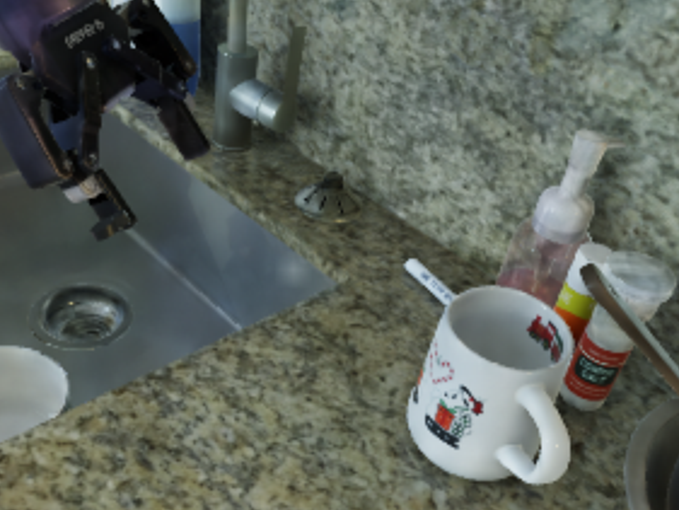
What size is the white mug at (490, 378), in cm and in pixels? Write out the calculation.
True size ≈ 13.6 cm
Opposite edges: (488, 480), (492, 285)
Apparent size = √((492 - 488)² + (480 - 285)²) = 195 px
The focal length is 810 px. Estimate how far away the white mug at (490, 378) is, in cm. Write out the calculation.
Distance from the camera = focal length · true size / apparent size = 810 · 13.6 / 195 = 56.5 cm
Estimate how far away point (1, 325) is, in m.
0.871
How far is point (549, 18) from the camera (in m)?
0.622
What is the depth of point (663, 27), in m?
0.563
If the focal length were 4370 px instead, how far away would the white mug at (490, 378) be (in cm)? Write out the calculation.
Distance from the camera = focal length · true size / apparent size = 4370 · 13.6 / 195 = 304.8 cm
